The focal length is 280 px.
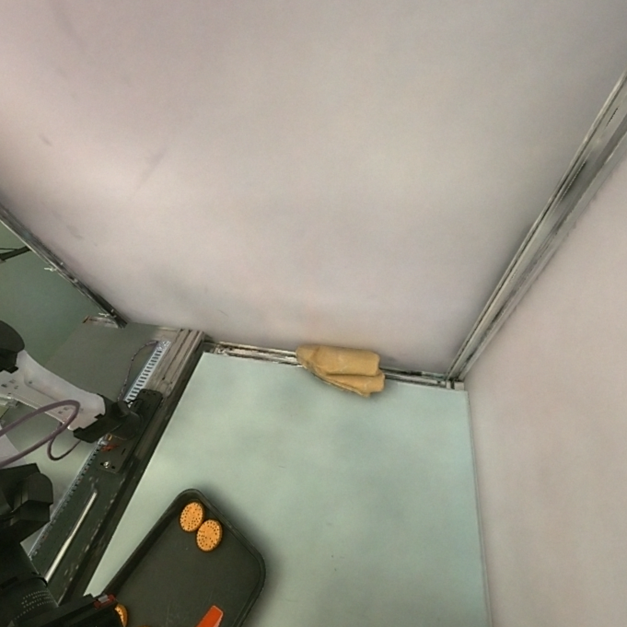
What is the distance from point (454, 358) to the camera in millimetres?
673

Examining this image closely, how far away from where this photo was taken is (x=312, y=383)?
71.4 centimetres

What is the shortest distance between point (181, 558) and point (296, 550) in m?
0.23

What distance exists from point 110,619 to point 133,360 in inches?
27.22

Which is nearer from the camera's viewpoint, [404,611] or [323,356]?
[404,611]

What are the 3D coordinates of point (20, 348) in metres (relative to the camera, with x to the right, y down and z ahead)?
(-0.465, 0.060, 0.422)

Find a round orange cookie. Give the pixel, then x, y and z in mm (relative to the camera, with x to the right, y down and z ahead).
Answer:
[193,516], at (-247, 422, 548)

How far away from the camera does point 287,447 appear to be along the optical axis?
0.62 meters

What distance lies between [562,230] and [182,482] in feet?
2.65

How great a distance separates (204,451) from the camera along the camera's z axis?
0.64 metres

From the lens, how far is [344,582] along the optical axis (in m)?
0.48

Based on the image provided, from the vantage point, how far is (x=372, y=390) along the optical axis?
656mm

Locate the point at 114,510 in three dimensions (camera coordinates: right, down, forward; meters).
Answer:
(-0.447, 0.448, 0.594)

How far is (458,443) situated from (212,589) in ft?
1.81

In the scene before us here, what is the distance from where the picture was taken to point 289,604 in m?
0.47

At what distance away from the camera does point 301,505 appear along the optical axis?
55.2 cm

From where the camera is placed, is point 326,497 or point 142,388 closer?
point 326,497

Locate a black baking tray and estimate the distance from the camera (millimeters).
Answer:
(170, 563), 515 millimeters

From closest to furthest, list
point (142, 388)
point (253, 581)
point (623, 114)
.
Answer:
point (623, 114) → point (253, 581) → point (142, 388)

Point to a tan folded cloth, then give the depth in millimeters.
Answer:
(335, 362), 702 millimeters
